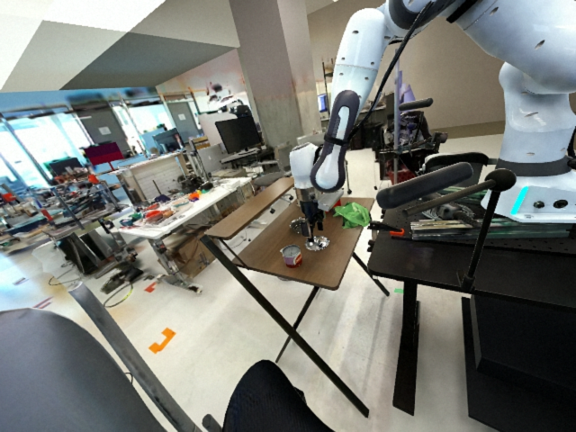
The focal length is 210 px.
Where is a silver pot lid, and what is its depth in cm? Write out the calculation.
Location: (315, 246)
Edge pixels: (305, 243), (328, 243)
Span in the image = 328 - 305 = 23 px
Real span ≈ 9.3 cm
Depth = focal length · real span / span in the image = 210 · 9.3 / 23 = 84.9 cm
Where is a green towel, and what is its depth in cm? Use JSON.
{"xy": [352, 220], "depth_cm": 88.1}
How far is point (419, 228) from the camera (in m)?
0.608
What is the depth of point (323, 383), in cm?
103.1
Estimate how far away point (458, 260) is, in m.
0.540
